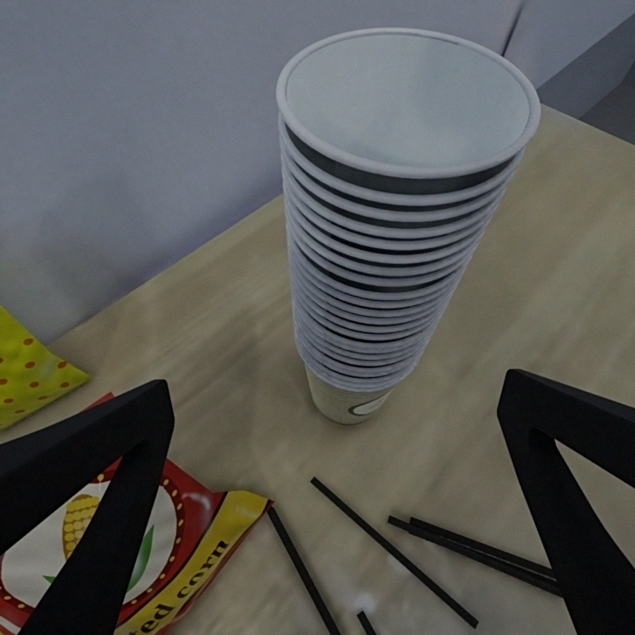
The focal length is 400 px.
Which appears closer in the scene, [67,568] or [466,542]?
[67,568]

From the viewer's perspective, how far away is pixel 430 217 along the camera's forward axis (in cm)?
10.5

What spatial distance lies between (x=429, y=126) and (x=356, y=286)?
69 millimetres

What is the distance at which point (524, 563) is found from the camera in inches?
9.51

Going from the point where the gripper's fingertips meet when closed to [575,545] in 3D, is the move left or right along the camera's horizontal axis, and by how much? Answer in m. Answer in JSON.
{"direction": "right", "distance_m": 0.043}

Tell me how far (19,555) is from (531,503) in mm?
191

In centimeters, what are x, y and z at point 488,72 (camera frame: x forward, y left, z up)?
(12.5, -5.3, 7.6)

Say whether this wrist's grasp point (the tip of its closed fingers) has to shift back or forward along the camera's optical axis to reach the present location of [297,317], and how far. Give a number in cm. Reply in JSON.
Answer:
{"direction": "forward", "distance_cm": 8.6}

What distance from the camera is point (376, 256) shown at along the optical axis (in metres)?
0.12

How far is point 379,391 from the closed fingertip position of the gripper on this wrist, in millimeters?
126

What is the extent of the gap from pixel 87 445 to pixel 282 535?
21.3cm

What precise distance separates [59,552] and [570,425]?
19.8cm

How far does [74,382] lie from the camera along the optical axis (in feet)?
0.94

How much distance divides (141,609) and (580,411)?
0.22 meters

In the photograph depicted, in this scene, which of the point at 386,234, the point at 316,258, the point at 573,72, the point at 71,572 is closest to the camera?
the point at 71,572

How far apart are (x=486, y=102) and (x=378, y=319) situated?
0.261ft

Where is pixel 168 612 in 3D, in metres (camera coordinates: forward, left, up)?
(0.210, 0.078, -0.155)

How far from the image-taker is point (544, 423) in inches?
3.18

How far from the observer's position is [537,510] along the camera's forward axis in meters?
0.08

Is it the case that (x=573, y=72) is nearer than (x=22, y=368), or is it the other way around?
(x=22, y=368)

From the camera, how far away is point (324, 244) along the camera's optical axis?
12.8cm

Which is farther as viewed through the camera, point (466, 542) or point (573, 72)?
point (573, 72)

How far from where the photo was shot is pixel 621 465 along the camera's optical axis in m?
0.06

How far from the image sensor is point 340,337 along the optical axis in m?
0.17

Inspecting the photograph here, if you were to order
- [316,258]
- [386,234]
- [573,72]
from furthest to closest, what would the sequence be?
1. [573,72]
2. [316,258]
3. [386,234]

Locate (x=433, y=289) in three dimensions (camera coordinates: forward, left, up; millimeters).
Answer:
(138, -40, 10)

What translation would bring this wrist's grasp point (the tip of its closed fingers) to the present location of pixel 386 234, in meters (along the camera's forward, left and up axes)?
(0.010, -0.014, 0.042)
